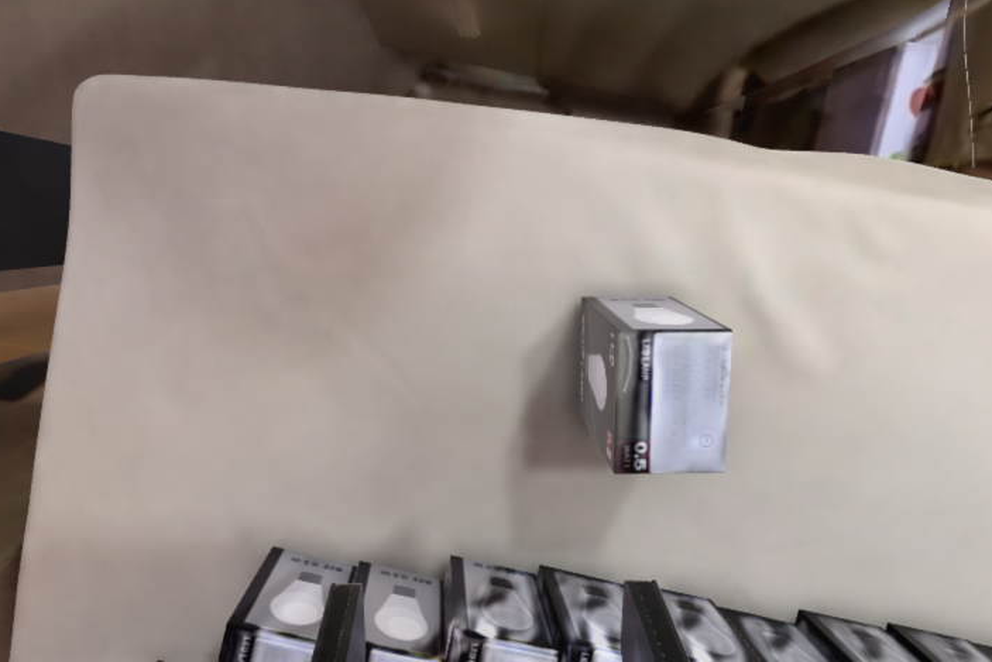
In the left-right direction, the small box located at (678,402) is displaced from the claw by 65 mm right.
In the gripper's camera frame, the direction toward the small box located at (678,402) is up.
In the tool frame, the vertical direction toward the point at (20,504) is down.
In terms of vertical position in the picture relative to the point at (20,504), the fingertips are further down.
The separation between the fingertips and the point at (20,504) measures 394 mm.
